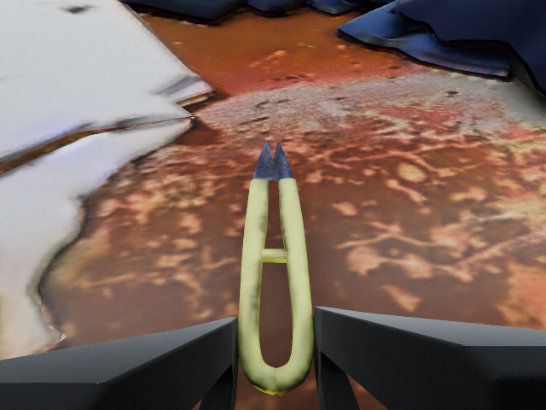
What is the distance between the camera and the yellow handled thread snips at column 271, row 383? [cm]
8.5
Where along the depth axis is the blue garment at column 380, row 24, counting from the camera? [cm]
29.2
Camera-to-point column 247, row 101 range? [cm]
23.3
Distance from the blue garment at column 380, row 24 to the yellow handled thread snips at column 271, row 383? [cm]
29.4
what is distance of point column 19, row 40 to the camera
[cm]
26.6
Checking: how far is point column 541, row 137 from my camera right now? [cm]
20.3
